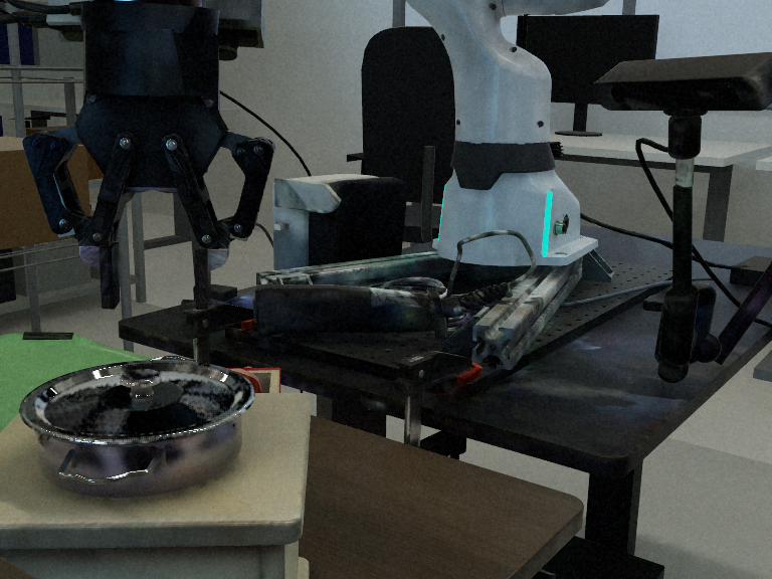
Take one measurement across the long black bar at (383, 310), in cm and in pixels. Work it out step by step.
Physical size: about 21.9 cm
Endpoints: (253, 311), (469, 310)
Apparent size = sqrt((469 - 253)^2 + (311 - 310)^2) = 216 px
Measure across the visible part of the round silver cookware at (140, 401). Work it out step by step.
Physical size: about 9.7 cm
Endpoints: (22, 411), (255, 392)
Apparent size = sqrt((255 - 22)^2 + (411 - 392)^2) = 234 px
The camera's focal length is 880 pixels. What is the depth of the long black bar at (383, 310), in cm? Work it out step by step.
Distance = focal length * physical size / apparent size = 880 * 21.9 / 216 = 89.2 cm
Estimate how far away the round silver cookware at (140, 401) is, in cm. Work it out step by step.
Distance = focal length * physical size / apparent size = 880 * 9.7 / 234 = 36.5 cm
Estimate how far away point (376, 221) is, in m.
1.17
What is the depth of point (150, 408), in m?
0.37
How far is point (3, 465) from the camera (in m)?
0.39
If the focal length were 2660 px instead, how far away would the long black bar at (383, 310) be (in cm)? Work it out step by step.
Distance = focal length * physical size / apparent size = 2660 * 21.9 / 216 = 269.7 cm
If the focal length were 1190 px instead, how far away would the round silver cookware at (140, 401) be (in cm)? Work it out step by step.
Distance = focal length * physical size / apparent size = 1190 * 9.7 / 234 = 49.3 cm
